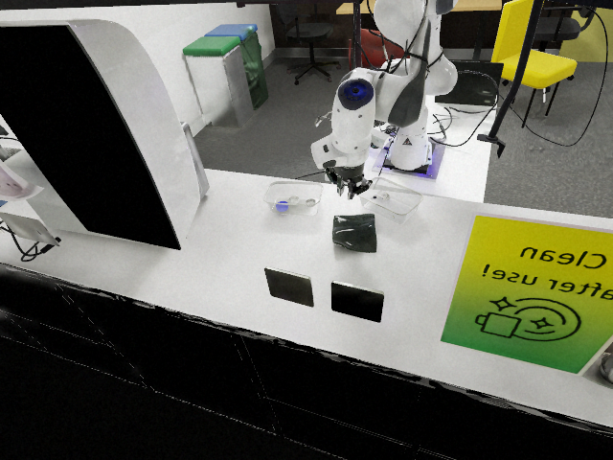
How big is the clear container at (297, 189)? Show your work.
True size: about 17.8 cm
Opposite edges: (264, 196), (320, 199)
Size in pixels = sqrt((320 - 264)^2 + (199 - 196)^2) = 56 px
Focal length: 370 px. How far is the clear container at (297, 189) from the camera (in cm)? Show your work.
Distance = focal length * true size / size in pixels = 370 * 17.8 / 56 = 117.6 cm
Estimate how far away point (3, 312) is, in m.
1.513
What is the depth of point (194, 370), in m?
1.187
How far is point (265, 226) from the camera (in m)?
1.099
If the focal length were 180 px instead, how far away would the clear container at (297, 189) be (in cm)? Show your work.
Distance = focal length * true size / size in pixels = 180 * 17.8 / 56 = 57.2 cm
